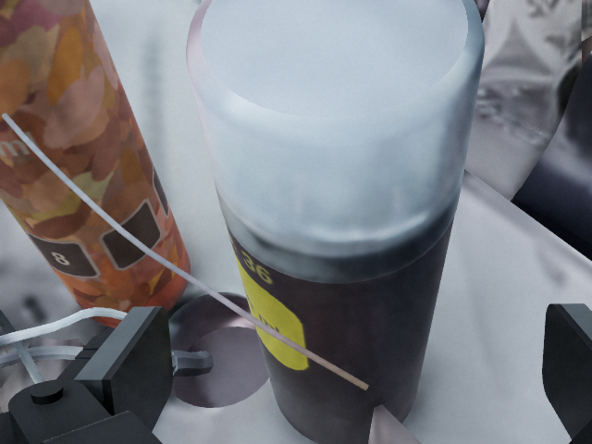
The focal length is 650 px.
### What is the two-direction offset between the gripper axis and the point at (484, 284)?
Right 6.8 cm, down 4.6 cm

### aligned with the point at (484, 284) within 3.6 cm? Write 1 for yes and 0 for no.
0

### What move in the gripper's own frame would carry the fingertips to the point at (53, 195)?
Left 10.6 cm, up 1.5 cm, forward 7.8 cm

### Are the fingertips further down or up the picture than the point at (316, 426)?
Up

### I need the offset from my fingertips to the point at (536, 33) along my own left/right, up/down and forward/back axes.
Right 13.3 cm, up 7.6 cm, forward 34.9 cm

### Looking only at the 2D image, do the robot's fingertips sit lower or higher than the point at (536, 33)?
Lower

